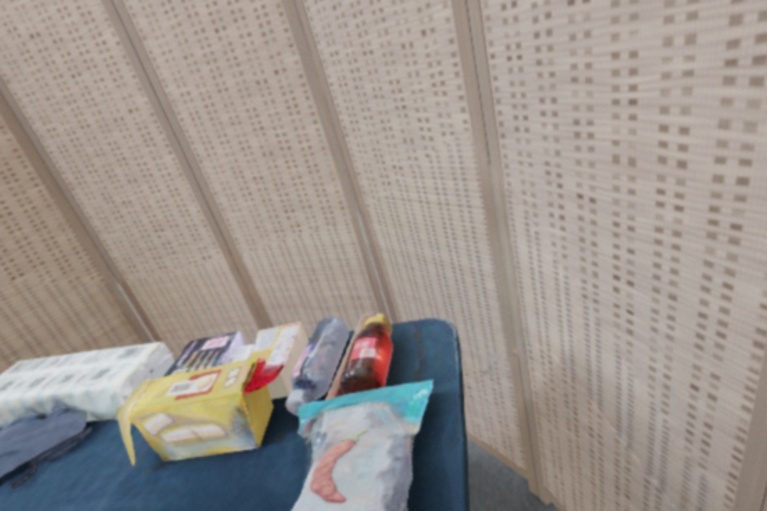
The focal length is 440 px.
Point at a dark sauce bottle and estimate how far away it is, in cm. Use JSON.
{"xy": [378, 352], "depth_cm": 57.9}
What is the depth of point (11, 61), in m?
1.232
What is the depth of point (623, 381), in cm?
70.1
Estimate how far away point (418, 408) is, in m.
0.499
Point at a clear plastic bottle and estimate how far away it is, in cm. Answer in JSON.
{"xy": [313, 378], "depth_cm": 57.2}
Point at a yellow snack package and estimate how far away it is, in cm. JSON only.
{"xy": [196, 414], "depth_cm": 52.6}
